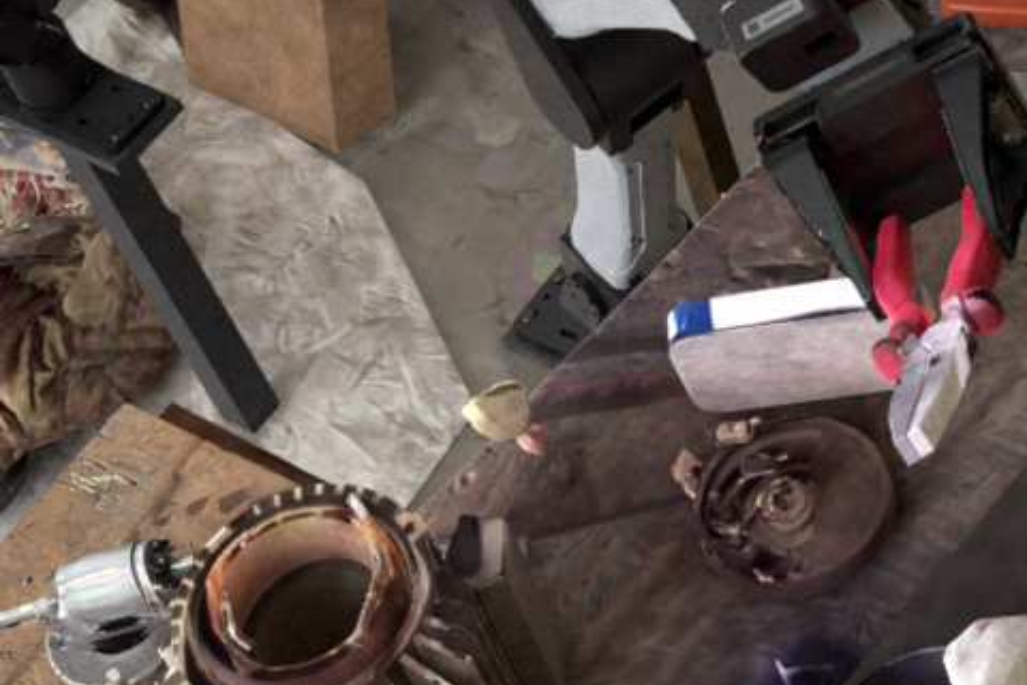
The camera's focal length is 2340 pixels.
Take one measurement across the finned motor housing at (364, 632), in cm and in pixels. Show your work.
Real span: about 17.6 cm
Opposite edges: (171, 632), (560, 632)
Span in pixels = 560 - 171 = 389 px
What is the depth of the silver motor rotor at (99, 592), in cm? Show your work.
Real span: about 5.2 cm
Opposite edges: (89, 554), (111, 635)
Span in pixels = sqrt((111 - 89)^2 + (635 - 554)^2) = 84 px
Distance = focal length * real span / span in pixels = 2340 * 5.2 / 84 = 144.9 cm
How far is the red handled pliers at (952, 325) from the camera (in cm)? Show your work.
Real span: about 3.8 cm
Opposite edges: (892, 324), (1000, 327)
Span in pixels = sqrt((1000 - 892)^2 + (327 - 324)^2) = 108 px
Distance = focal length * real span / span in pixels = 2340 * 3.8 / 108 = 82.3 cm
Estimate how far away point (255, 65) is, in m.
2.569
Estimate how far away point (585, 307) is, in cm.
154.5
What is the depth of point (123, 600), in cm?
145.8
